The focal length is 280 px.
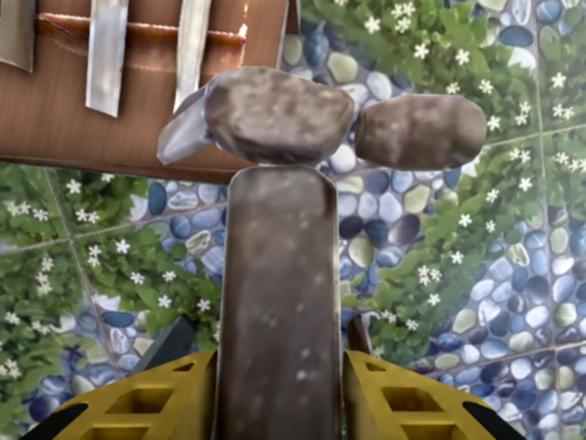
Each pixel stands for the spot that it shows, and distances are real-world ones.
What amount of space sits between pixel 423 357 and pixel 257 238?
581 millimetres

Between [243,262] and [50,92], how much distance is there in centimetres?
23.3

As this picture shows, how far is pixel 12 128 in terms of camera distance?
21.0cm

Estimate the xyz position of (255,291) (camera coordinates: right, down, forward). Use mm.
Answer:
(-10, 20, 79)

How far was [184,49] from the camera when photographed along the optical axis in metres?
0.202

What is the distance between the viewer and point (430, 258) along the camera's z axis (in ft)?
1.656

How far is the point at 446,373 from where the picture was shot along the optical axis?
0.545 m

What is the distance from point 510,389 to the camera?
1.825ft

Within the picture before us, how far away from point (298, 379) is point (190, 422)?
0.026 metres

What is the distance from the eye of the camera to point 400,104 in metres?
0.088

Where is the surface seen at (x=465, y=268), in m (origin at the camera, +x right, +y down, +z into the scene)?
(0.312, 0.087, 0.511)

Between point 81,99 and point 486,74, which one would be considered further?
point 486,74

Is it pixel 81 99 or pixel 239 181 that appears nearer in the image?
pixel 239 181

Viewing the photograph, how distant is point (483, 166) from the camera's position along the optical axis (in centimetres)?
48.1

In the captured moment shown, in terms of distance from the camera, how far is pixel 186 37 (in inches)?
7.90

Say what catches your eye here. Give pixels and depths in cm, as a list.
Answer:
- long pale strip (103,91): 20.6 cm
- brown hammer (298,227): 8.4 cm

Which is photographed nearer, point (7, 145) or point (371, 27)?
point (7, 145)

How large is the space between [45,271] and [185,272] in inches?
9.30
